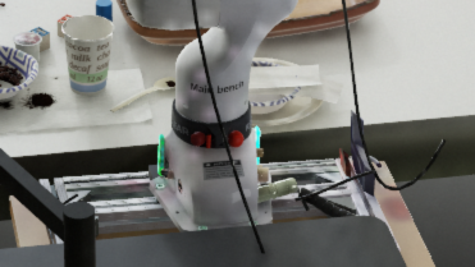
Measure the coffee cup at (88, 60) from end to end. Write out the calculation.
Physical size ≈ 13.5 cm
Opposite edges: (88, 15), (88, 95)
Size in the image = 95 − 15 = 80 px
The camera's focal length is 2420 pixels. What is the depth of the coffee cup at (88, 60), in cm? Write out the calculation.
Distance = focal length × physical size ÷ size in the image = 2420 × 13.5 ÷ 80 = 408.4 cm
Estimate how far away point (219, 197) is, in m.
3.586
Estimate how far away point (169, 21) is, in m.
3.497
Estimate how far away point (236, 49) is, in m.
3.541
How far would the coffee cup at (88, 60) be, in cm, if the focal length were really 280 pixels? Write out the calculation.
Distance = focal length × physical size ÷ size in the image = 280 × 13.5 ÷ 80 = 47.2 cm
